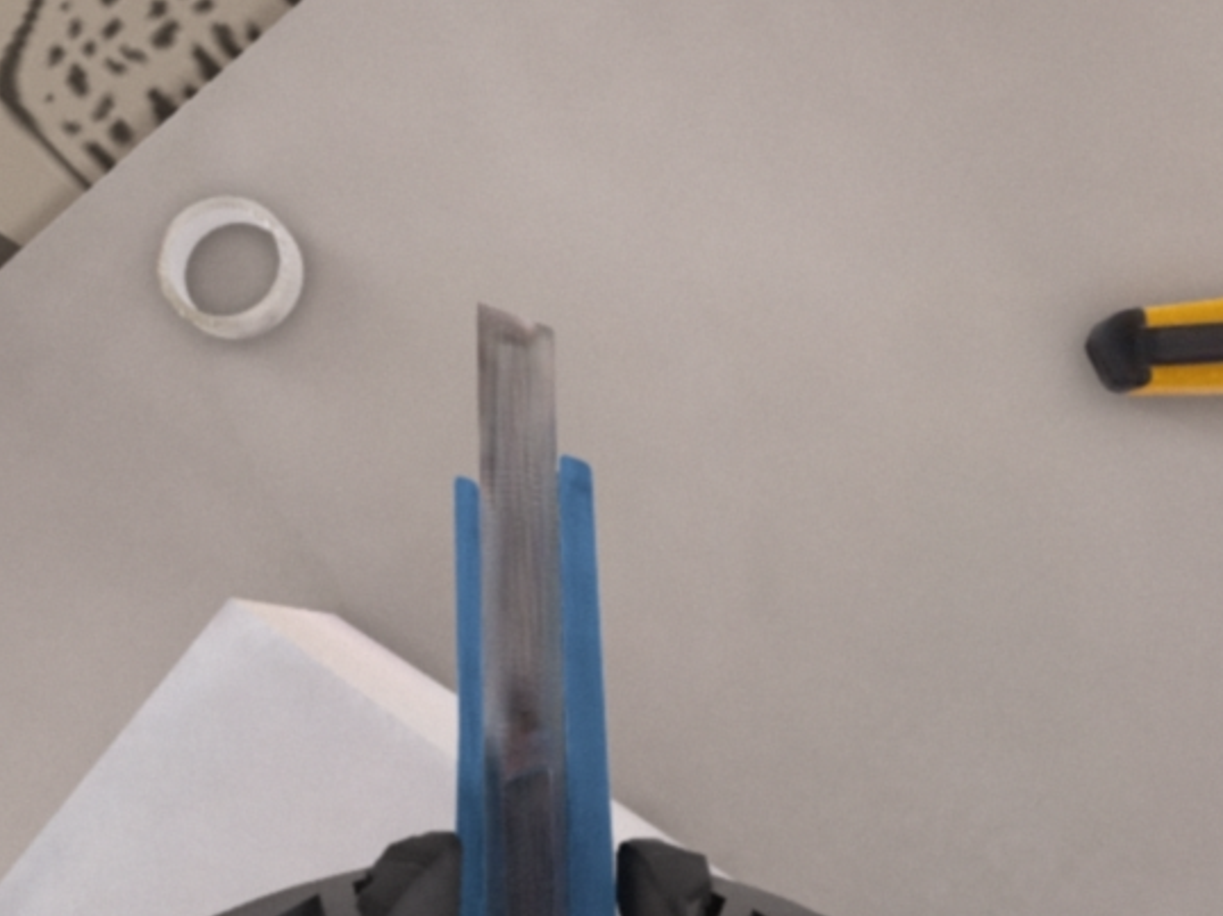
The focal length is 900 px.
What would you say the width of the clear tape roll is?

0.047 m

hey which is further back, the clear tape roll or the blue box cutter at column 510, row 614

the clear tape roll

